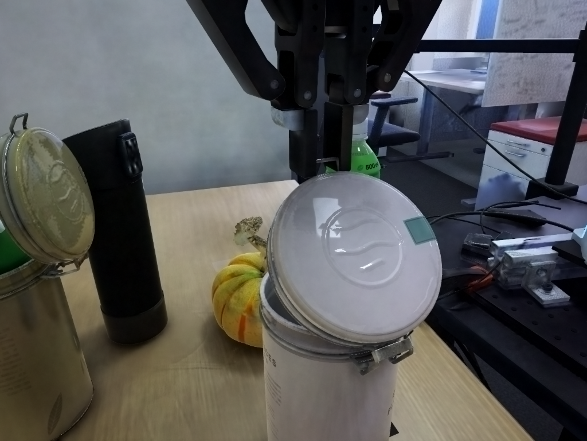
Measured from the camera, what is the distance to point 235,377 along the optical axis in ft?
1.27

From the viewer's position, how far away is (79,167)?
1.029 feet

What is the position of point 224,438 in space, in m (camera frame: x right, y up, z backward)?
(-0.056, -0.178, -0.329)

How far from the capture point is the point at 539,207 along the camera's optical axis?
2.401ft

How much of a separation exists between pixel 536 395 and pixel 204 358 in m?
0.32

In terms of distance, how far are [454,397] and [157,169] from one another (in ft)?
2.32

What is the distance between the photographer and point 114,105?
0.79 metres

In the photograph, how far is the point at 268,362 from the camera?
0.25 metres

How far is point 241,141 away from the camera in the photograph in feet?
2.88

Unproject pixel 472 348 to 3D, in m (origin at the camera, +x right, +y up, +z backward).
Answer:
(0.197, -0.140, -0.445)

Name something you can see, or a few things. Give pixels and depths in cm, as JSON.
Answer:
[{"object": "black tumbler", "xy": [135, 300], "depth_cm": 41.2}, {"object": "white canister", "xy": [347, 255], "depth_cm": 19.8}, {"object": "office chair", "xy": [376, 131], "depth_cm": 201.6}]

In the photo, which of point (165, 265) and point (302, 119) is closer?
point (302, 119)

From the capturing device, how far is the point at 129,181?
0.37 metres

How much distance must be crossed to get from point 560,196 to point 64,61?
37.44 inches

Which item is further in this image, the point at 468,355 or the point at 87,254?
the point at 468,355

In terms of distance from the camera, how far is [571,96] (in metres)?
0.71

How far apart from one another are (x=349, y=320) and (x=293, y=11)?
0.474 ft

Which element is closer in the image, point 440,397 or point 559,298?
point 440,397
